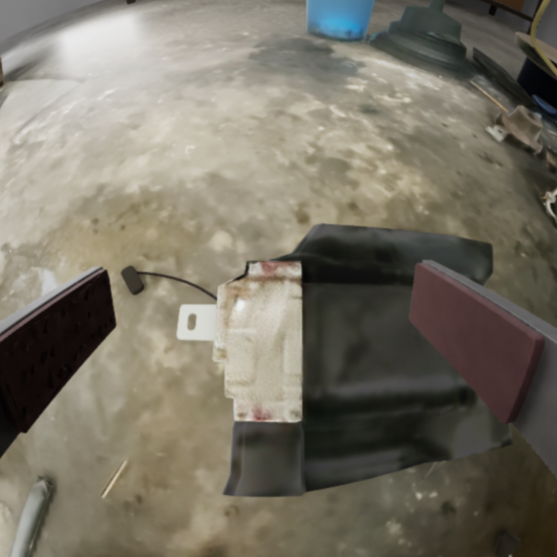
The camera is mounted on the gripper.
**Question:** Guess how far the spot at (x=49, y=295) is from the lens. Answer in meters. No need to be exact. Tell me briefly.
**Answer:** It's 0.07 m away.

**Question:** Guess how far the spot at (x=288, y=356) is from the lens. Answer in meters. No need to be exact. Tell me briefly.
**Answer:** It's 0.21 m away.

**Question:** Guess how far the spot at (x=206, y=325) is from the lens. Answer in meters. No need to be exact. Tell me briefly.
**Answer:** It's 0.23 m away.

